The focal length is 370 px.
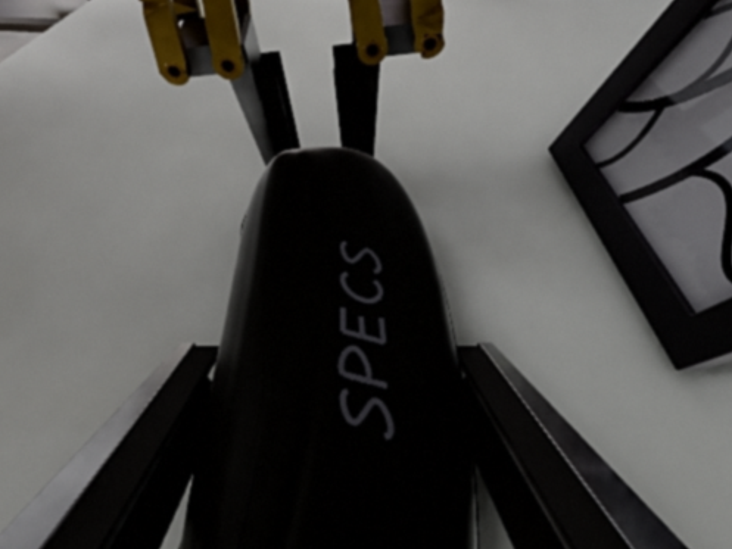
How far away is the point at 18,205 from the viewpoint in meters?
0.191

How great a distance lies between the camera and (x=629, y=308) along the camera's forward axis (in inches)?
6.08

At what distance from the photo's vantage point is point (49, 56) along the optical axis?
280mm

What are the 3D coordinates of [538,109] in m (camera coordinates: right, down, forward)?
(0.099, -0.100, 0.219)

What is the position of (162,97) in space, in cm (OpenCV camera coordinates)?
(-14.6, -12.8, 24.1)

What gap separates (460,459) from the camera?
8.9cm

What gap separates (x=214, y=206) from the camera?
0.186 metres

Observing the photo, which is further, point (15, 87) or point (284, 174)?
point (15, 87)

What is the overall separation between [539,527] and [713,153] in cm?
13.2

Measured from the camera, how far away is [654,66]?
0.148 metres

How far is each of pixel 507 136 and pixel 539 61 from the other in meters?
0.084

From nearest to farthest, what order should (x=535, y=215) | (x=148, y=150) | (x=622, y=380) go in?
(x=622, y=380) < (x=535, y=215) < (x=148, y=150)

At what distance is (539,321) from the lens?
15.2 centimetres

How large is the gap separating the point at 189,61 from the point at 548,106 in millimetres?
199

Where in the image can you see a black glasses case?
[338, 368]

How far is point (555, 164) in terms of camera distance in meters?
0.196

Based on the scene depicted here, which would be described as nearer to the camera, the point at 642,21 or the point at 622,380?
the point at 622,380

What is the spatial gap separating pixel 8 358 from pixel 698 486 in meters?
0.250
